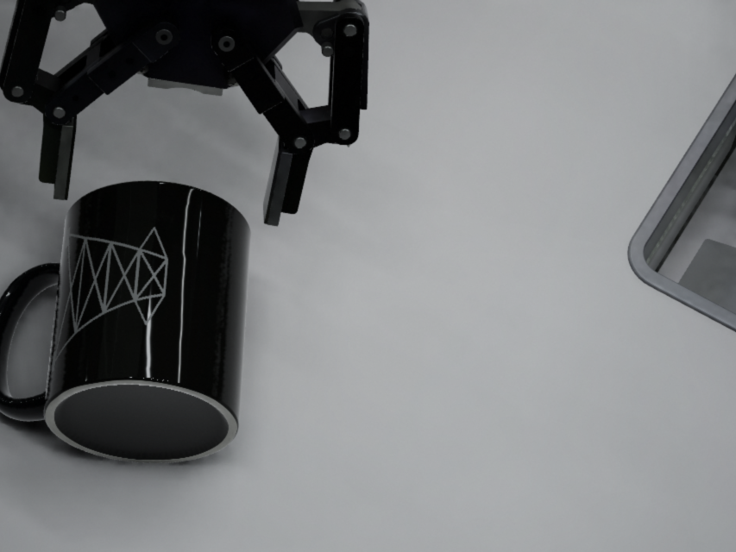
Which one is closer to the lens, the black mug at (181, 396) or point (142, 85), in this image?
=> black mug at (181, 396)
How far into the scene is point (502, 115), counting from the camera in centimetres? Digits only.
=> 103.7
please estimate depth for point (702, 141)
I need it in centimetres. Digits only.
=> 103.4
